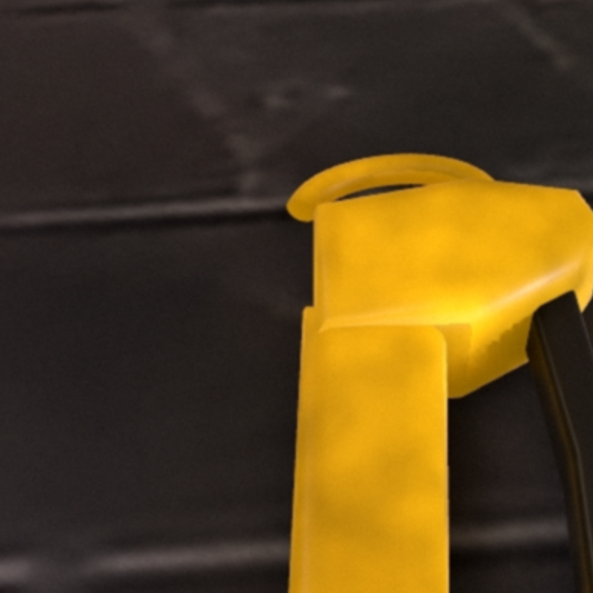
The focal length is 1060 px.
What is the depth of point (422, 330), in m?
0.20
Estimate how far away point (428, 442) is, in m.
0.18
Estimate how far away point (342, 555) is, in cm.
16.9
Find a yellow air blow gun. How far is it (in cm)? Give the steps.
Pixel: (452, 287)
Opposite edges: (573, 190), (573, 570)
Size in pixels = 570 - 190 = 380 px
True size: about 7.5 cm
Depth = focal length * true size / size in pixels = 1060 * 7.5 / 380 = 20.9 cm
